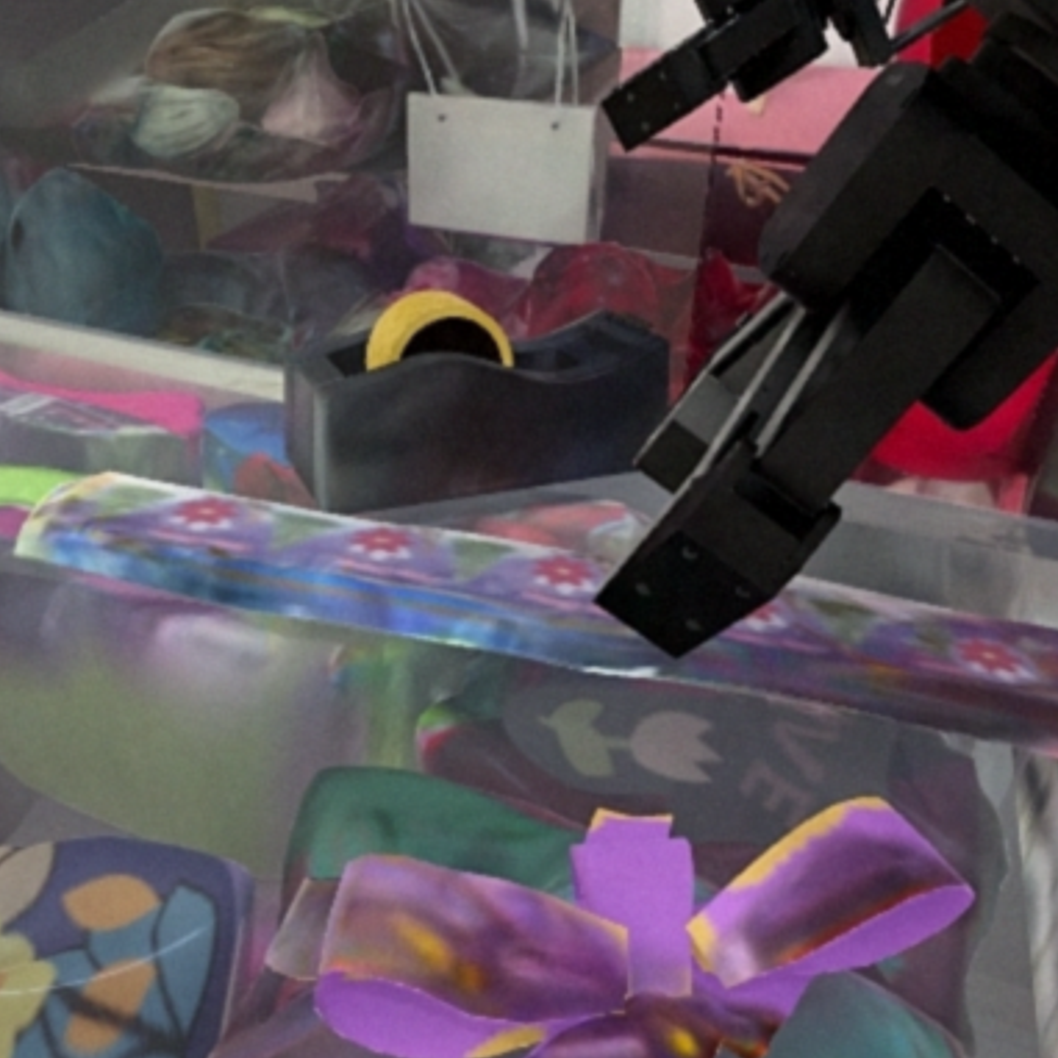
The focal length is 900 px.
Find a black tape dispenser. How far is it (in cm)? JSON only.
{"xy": [342, 409], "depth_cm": 29.6}
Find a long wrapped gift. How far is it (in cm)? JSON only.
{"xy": [334, 584], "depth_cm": 25.5}
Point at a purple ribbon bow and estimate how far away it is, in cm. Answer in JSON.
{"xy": [667, 973], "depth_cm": 13.2}
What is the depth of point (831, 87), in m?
0.793
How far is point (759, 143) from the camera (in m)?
0.833
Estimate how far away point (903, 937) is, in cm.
14.6
